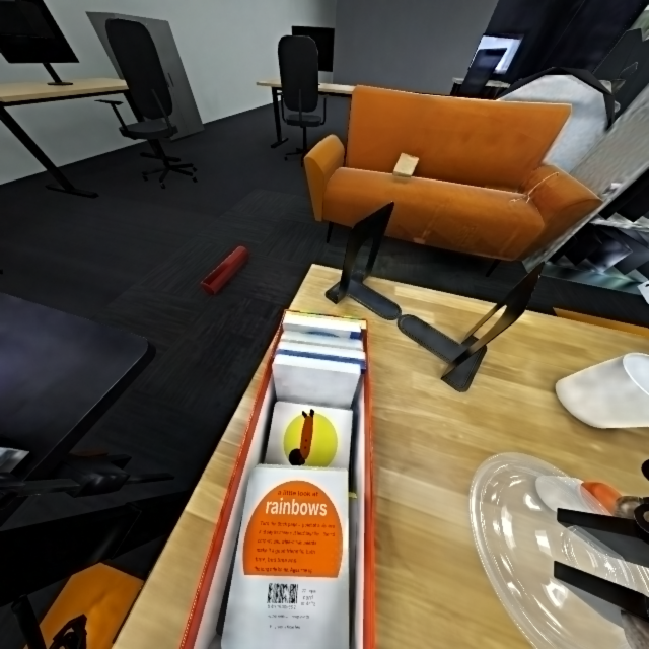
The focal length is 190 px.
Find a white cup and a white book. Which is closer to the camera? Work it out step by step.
White cup: at (608, 380), depth ≈ 23.5 cm
White book: at (302, 381), depth ≈ 20.6 cm
Comparison: 20.6 < 23.5
Closer: white book
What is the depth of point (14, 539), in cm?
26.6
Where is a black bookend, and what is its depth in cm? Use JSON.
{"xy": [465, 372], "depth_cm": 30.2}
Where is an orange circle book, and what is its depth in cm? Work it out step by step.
Pixel: (310, 521)
Opposite edges: (236, 556), (348, 556)
Apparent size = 348 - 236 = 112 px
Real size ≈ 8.7 cm
Depth = focal length × real size / apparent size = 190 × 8.7 / 112 = 14.8 cm
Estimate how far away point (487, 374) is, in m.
0.304
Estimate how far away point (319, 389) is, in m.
0.213
